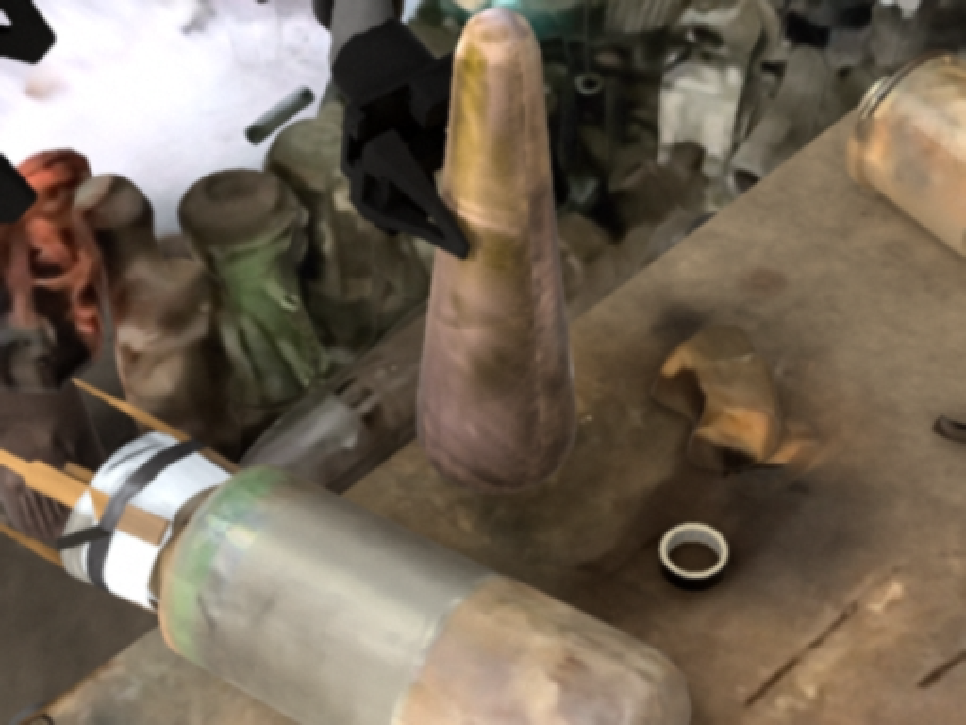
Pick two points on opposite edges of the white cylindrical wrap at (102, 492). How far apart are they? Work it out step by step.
Real span ~ 11.8 cm
Edges: (60, 564), (147, 415)
Span in pixels = sqrt((147 - 60)**2 + (564 - 415)**2) = 173 px
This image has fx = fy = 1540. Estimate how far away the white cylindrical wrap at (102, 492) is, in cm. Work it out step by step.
Distance from the camera = focal length * real span / span in pixels = 1540 * 11.8 / 173 = 105.0 cm
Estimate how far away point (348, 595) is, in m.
0.882
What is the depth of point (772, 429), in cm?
109.7
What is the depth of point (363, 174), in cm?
87.0
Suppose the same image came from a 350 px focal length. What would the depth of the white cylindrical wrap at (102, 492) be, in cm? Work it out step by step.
Distance from the camera = focal length * real span / span in pixels = 350 * 11.8 / 173 = 23.9 cm
